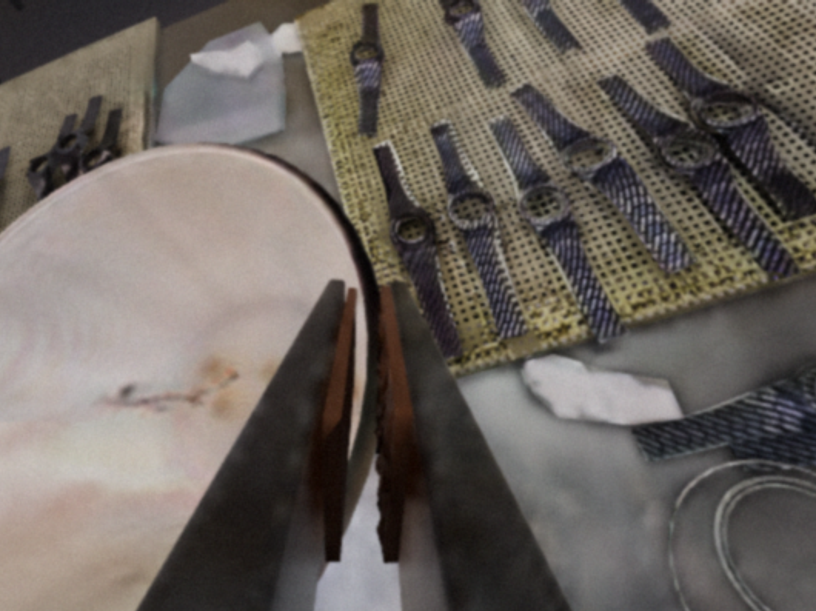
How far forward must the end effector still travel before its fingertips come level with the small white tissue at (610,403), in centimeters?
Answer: 9.4
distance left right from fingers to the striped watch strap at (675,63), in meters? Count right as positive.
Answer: +0.260
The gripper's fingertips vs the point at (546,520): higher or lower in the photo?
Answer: higher
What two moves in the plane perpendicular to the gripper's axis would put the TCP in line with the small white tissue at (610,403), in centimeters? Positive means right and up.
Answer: +15.0, -9.7
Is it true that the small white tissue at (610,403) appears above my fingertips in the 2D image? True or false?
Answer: false
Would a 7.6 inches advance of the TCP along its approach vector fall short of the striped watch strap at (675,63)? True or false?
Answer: true
